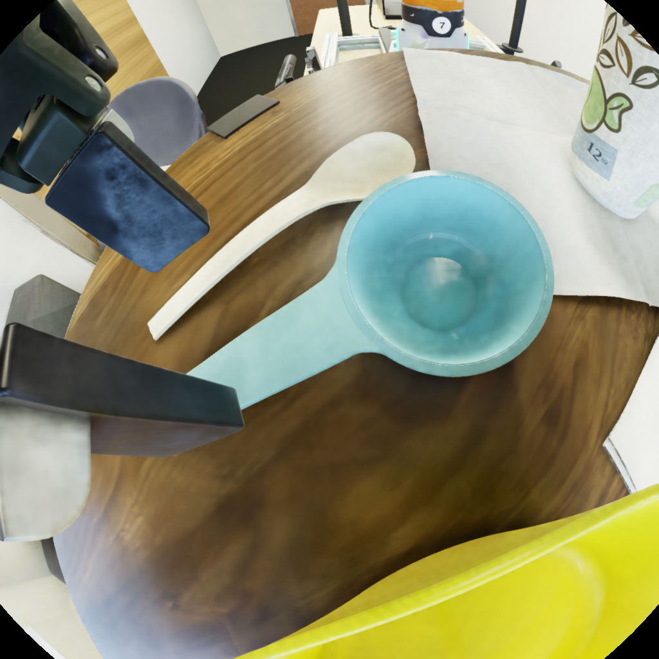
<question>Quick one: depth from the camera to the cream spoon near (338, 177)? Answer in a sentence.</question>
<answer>The scene depth at the cream spoon near (338, 177) is 4.8 inches.</answer>
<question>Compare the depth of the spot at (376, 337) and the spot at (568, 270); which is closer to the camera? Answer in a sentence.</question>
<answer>Of the spot at (376, 337) and the spot at (568, 270), nearest the camera position is the spot at (376, 337).</answer>
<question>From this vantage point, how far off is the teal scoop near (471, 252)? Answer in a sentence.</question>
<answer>The teal scoop near (471, 252) has a depth from the camera of 3.8 inches.</answer>
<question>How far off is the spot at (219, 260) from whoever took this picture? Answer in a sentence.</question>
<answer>Relative to the camera, the spot at (219, 260) sits at a depth of 4.5 inches.</answer>
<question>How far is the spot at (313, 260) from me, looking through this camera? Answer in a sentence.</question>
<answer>The distance from the camera to the spot at (313, 260) comes out to 4.6 inches.</answer>
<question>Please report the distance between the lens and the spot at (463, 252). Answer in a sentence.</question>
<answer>The scene depth at the spot at (463, 252) is 3.9 inches.</answer>
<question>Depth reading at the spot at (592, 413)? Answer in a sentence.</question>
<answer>The scene depth at the spot at (592, 413) is 3.2 inches.</answer>
